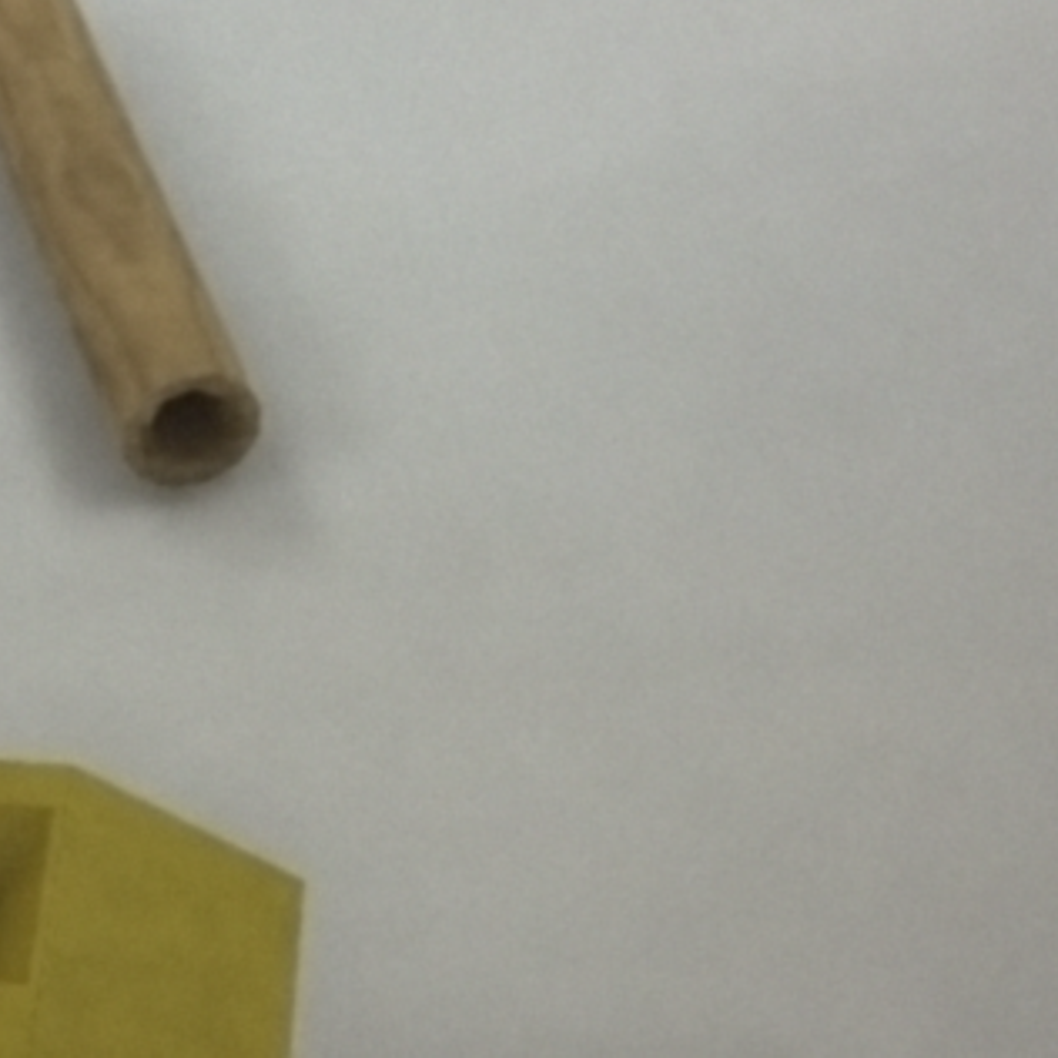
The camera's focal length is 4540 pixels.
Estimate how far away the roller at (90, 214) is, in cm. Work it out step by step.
True span ≈ 1.8 cm
Opposite edges: (33, 240), (160, 183)
Span in pixels = √((160 - 33)² + (240 - 183)²) = 139 px
Depth = focal length · true span / span in pixels = 4540 · 1.8 / 139 = 58.8 cm
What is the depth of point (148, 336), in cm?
57.0
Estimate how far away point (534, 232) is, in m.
0.62
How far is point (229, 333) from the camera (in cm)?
60.0
